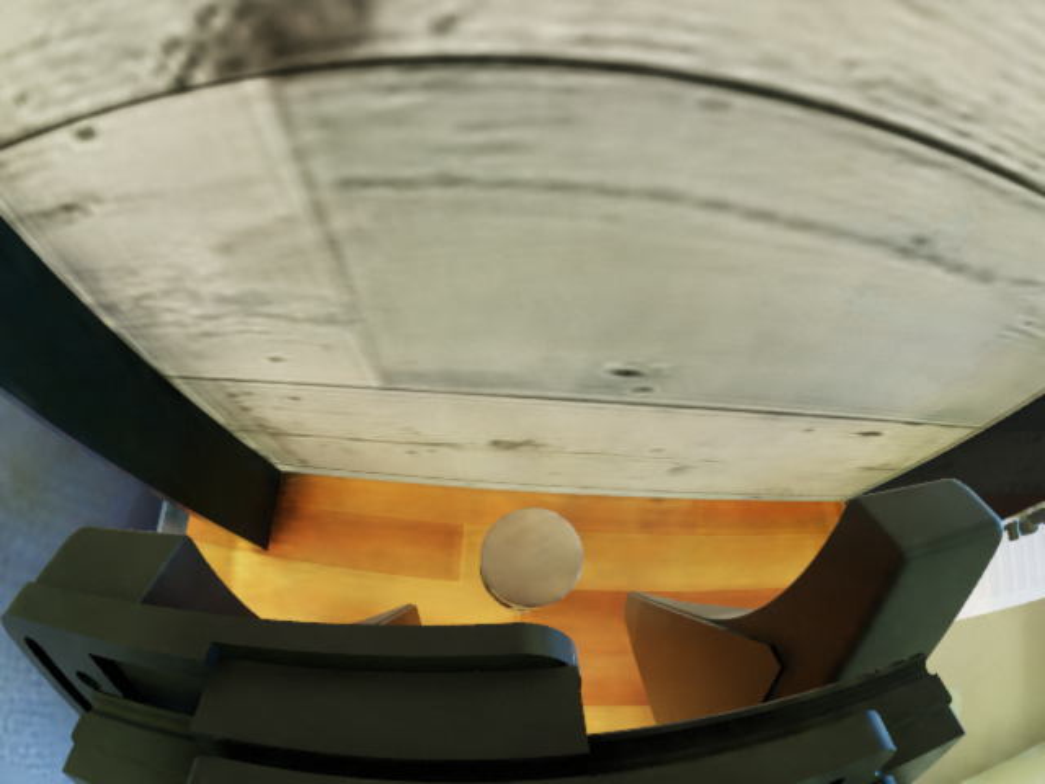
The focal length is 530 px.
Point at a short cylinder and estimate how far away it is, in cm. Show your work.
Position in the image: (526, 551)
Edge pixels: (480, 558), (582, 558)
Size in pixels = 582 - 480 = 102 px
True size ≈ 2.8 cm
Distance = focal length · true size / size in pixels = 530 · 2.8 / 102 = 14.5 cm
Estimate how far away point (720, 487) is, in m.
0.246
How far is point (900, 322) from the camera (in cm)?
10.6
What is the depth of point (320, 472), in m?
0.266
